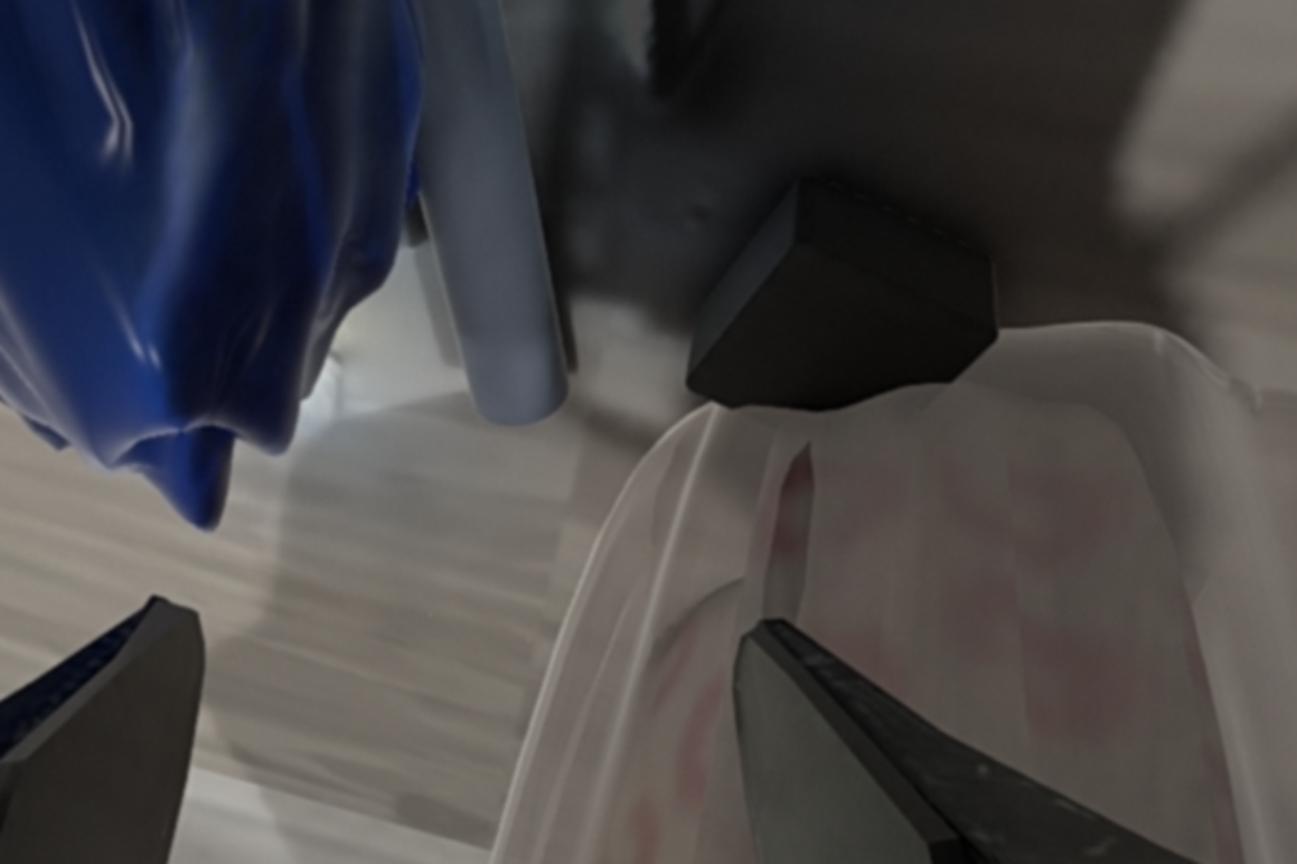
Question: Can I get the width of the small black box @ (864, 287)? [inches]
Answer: Best guess: 2.0 inches.

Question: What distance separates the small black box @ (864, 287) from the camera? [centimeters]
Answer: That's 24.6 centimeters.

